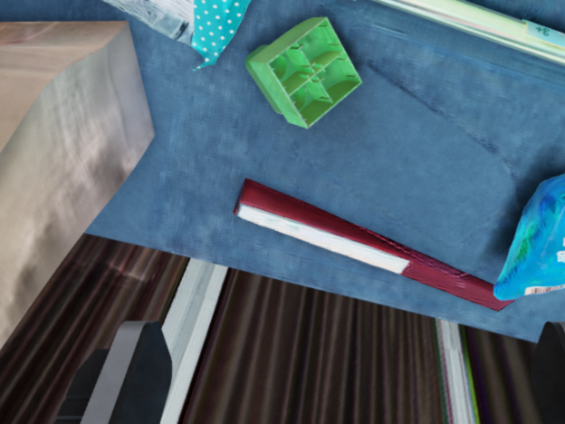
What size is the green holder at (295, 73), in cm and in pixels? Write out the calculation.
True span ≈ 7.8 cm
Edge pixels: (265, 97), (345, 52)
Span in pixels = √((345 − 265)² + (97 − 52)²) = 92 px
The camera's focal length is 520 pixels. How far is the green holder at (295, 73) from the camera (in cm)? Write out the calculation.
Depth = focal length × true span / span in pixels = 520 × 7.8 / 92 = 44.1 cm
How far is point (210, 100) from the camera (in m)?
0.48
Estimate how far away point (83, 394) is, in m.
0.10
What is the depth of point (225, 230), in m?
0.57
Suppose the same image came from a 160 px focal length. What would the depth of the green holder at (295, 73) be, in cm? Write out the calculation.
Depth = focal length × true span / span in pixels = 160 × 7.8 / 92 = 13.6 cm
